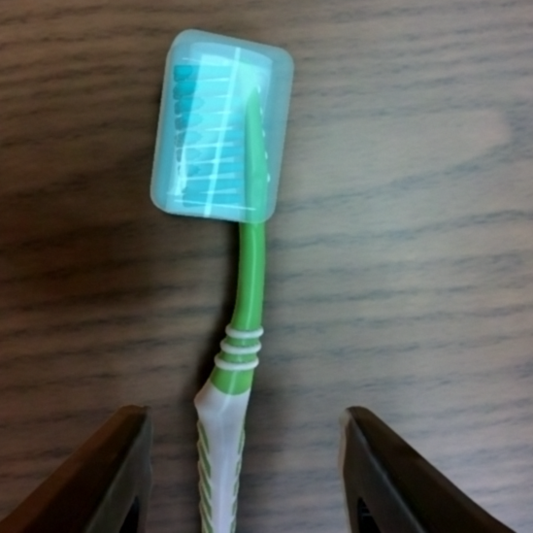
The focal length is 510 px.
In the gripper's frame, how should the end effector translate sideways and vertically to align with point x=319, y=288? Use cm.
Move 1.9 centimeters right and 1.3 centimeters up.
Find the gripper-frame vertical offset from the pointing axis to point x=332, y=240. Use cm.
Go 2.4 centimeters up.
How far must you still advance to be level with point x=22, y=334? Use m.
Roughly 0.031 meters.
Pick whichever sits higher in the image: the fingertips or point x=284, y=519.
In the image, the fingertips appear higher than point x=284, y=519.
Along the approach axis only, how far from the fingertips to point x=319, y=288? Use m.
That'd be 0.035 meters.
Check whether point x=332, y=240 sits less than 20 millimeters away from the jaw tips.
no
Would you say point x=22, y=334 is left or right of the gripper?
Left!
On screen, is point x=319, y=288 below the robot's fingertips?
No.
